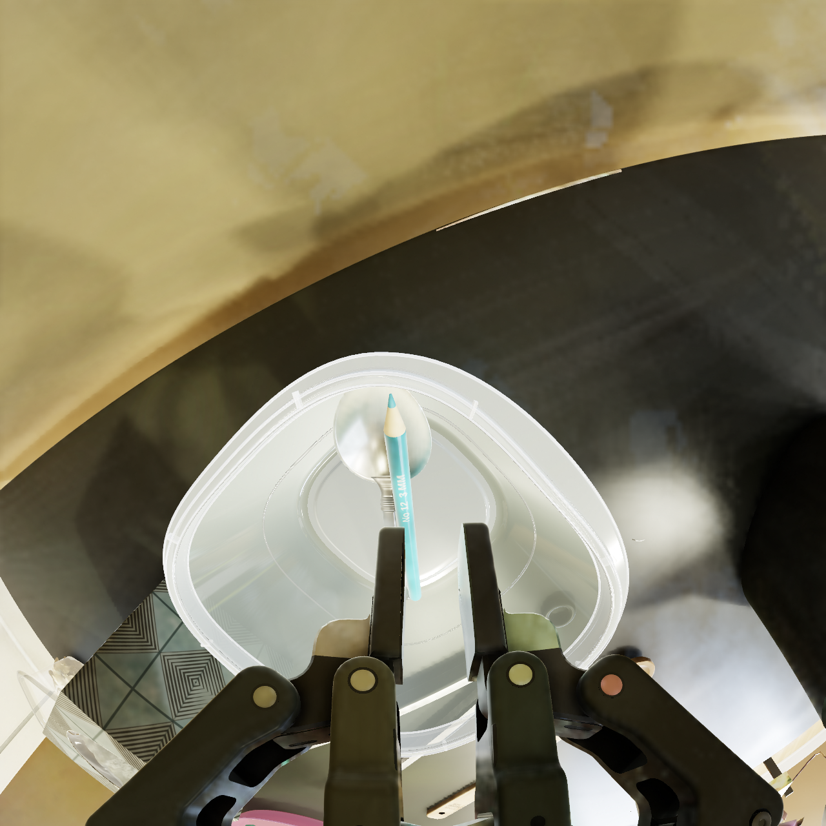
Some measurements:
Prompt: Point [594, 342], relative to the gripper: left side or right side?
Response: right

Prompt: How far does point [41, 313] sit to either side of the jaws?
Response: left by 13.5 cm

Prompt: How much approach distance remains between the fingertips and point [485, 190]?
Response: 17.8 cm

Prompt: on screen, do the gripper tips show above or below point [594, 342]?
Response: below

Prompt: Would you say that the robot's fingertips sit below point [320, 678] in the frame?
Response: no

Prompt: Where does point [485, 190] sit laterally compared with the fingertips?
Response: right by 3.7 cm

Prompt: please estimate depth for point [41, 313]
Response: 9.9 cm

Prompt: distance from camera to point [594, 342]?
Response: 19.9 cm

